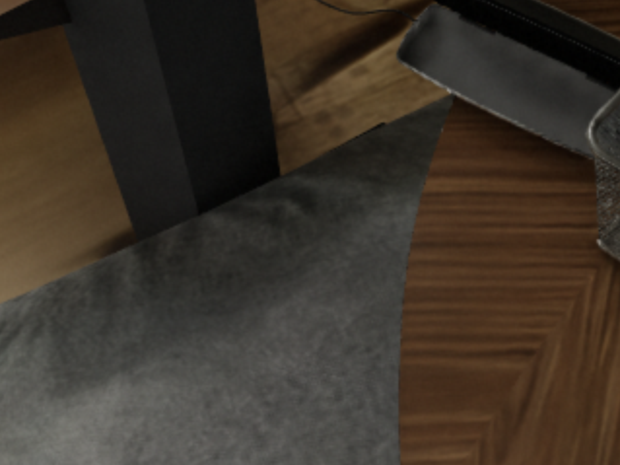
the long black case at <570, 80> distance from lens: 75 cm.
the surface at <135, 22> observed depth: 112 cm.
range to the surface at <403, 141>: 136 cm.
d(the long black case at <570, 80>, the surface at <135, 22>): 51 cm.
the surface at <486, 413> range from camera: 64 cm.
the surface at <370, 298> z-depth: 122 cm.
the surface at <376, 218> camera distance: 129 cm.
